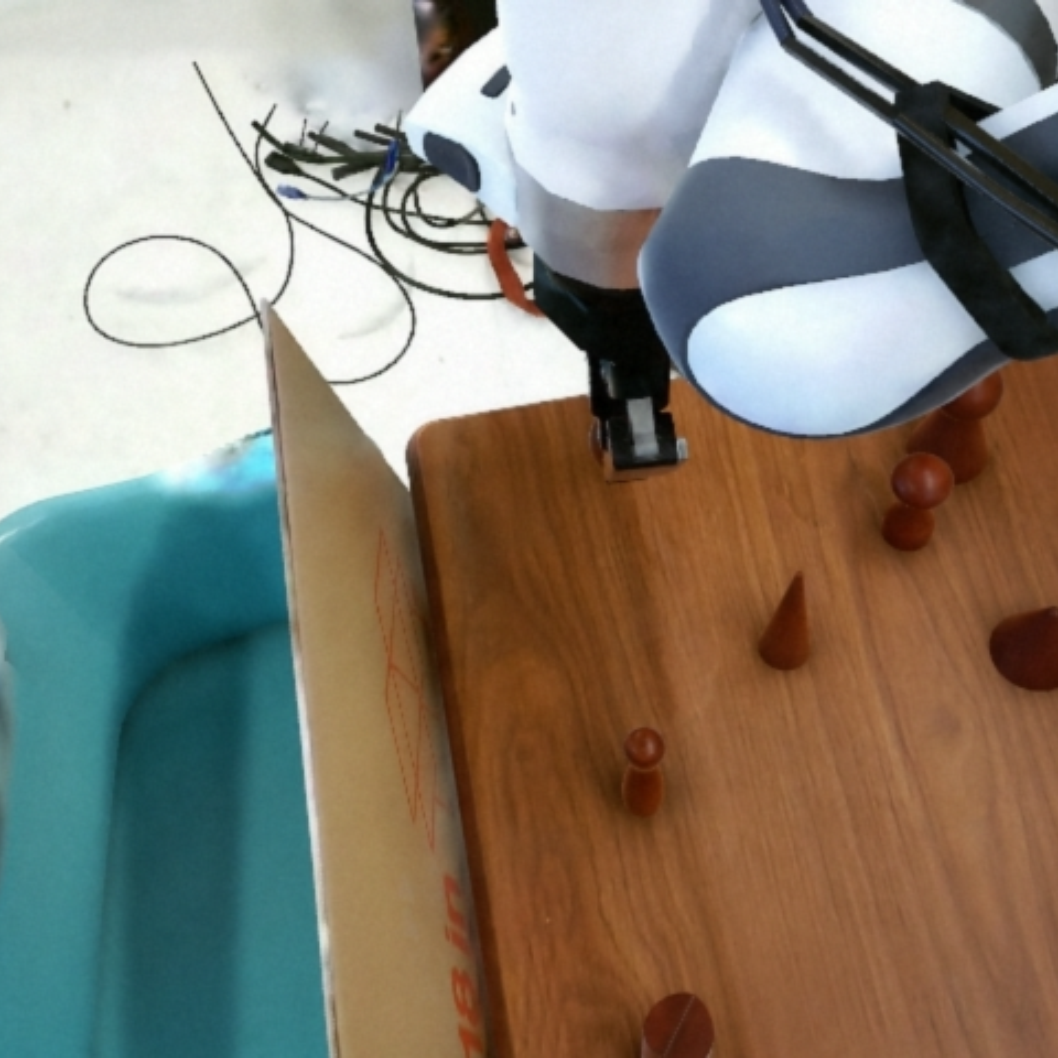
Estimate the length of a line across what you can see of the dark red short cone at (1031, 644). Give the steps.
Physical size ~ 3.8 cm
Edge pixels: (1015, 612), (1054, 689)
Size in pixels = sqrt((1054 - 1015)**2 + (689 - 612)**2) = 86 px
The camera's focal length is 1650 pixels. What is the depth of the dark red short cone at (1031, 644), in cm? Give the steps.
Distance = focal length * physical size / size in pixels = 1650 * 3.8 / 86 = 72.9 cm
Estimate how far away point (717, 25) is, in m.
0.506
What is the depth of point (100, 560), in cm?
88.1
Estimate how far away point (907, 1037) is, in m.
0.688
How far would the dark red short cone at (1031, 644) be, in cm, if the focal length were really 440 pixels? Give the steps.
Distance = focal length * physical size / size in pixels = 440 * 3.8 / 86 = 19.4 cm
